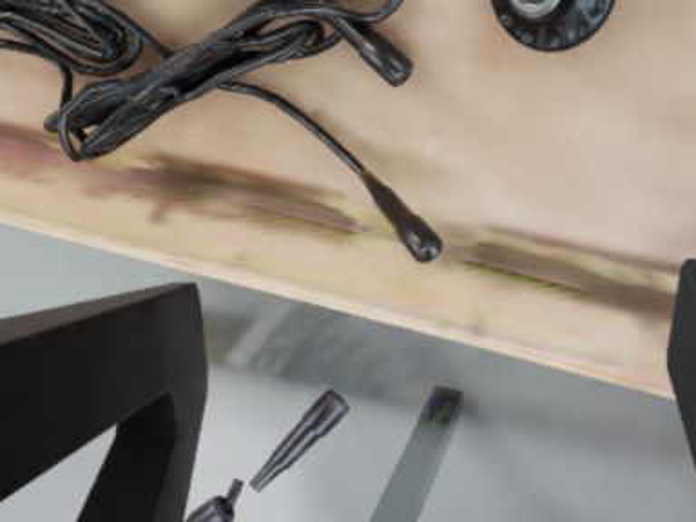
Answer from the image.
Which sits in front relative to the camera, the spot at (425, 272) or the spot at (193, 332)? The spot at (193, 332)
Which sits in front relative to the camera, the spot at (109, 504) or the spot at (305, 53)? The spot at (109, 504)
How much distance separates the camera from the spot at (223, 147) (centimeters)? No need to be exact. 32 cm
Would you say the black cable accessory seen at (80, 115) sits under 14 cm away from the camera? Reply YES or NO. NO
